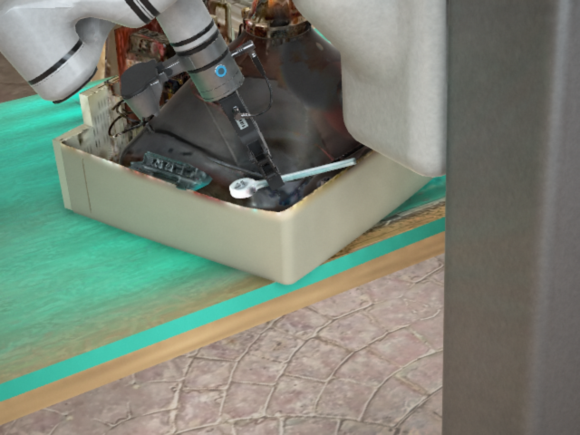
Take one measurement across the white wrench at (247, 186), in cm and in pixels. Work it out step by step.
Physical size ≈ 4.9 cm
Edge pixels: (230, 190), (268, 183)
Size in the image = √((268 - 230)² + (190 - 183)²) = 39 px
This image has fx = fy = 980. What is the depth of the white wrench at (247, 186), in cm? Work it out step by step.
Depth = focal length · physical size / size in the image = 980 · 4.9 / 39 = 123.1 cm
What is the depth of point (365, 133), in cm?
113.4
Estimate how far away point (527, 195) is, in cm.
95.0
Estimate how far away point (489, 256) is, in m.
1.030
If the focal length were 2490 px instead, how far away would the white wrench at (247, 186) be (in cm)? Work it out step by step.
Depth = focal length · physical size / size in the image = 2490 · 4.9 / 39 = 312.8 cm
